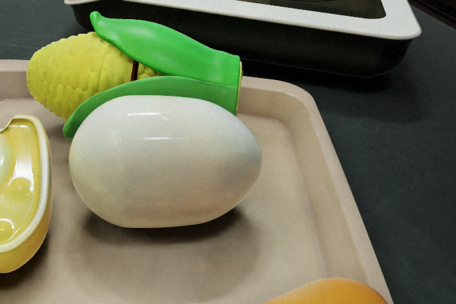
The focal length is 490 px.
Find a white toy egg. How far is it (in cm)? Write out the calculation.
Position in the image: (157, 184)
Opposite edges: (68, 161), (262, 161)
Span in pixels = 262 − 68 = 194 px
Real span ≈ 5.4 cm
Distance = focal length × real span ÷ span in pixels = 490 × 5.4 ÷ 194 = 13.6 cm
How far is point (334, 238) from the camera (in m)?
0.145
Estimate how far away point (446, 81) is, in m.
0.266
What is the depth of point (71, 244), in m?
0.142
